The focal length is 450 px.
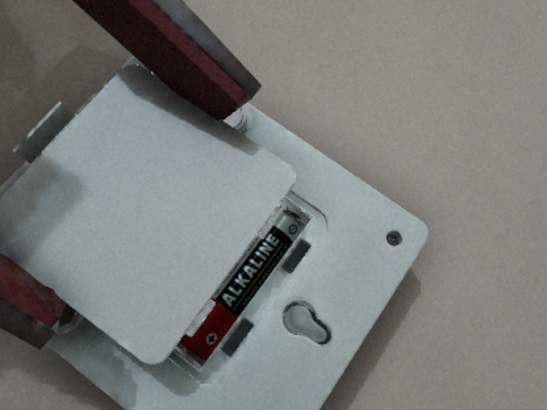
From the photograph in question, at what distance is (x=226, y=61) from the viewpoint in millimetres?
89

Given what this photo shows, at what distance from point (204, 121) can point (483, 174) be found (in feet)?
0.34

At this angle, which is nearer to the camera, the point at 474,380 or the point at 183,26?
the point at 183,26

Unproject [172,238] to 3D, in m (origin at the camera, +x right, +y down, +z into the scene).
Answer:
(-0.021, 0.007, 0.096)

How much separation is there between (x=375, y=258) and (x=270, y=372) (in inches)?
1.54

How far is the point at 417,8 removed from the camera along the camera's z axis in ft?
0.58

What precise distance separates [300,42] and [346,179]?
0.236 feet

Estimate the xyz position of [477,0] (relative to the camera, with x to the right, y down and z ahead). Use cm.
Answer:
(8.2, -8.2, 18.0)

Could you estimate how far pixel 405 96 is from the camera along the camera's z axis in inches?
6.50

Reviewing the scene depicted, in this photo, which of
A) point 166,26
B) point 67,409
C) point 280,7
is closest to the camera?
point 166,26

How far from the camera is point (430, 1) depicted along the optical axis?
0.587 ft

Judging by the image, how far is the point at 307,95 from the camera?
163 mm

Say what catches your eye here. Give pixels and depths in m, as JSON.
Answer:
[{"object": "white battery cover", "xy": [92, 204], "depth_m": 0.098}]

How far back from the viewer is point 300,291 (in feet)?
0.37

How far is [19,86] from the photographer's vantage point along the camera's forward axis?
158 millimetres

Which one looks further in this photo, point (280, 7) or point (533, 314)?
point (280, 7)

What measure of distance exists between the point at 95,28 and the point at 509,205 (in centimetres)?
16.1

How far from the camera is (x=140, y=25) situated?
8.8 cm
